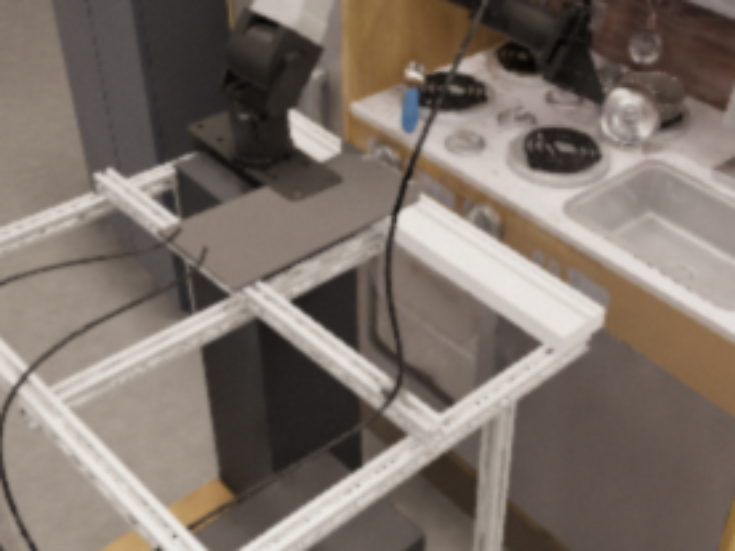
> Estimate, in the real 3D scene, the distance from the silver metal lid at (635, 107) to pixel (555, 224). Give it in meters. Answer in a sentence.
The straight-line distance between the silver metal lid at (635, 107) and pixel (555, 224) is 0.24 metres.
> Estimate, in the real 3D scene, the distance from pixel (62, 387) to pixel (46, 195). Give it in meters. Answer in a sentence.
The straight-line distance between pixel (62, 387) and pixel (46, 195) is 1.57 metres.
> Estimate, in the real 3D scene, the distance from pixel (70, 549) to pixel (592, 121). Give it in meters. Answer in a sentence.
The straight-line distance between pixel (70, 549) and pixel (592, 121) is 1.00 metres.
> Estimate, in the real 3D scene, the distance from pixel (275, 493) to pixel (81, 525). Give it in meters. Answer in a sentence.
The straight-line distance between pixel (275, 493) and pixel (81, 525) is 0.69 metres.
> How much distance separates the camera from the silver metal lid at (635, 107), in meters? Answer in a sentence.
Measured from the camera, the silver metal lid at (635, 107) is 1.33 metres away.
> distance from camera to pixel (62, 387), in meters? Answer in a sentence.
Pixel (62, 387) appears at a camera distance of 0.89 metres.
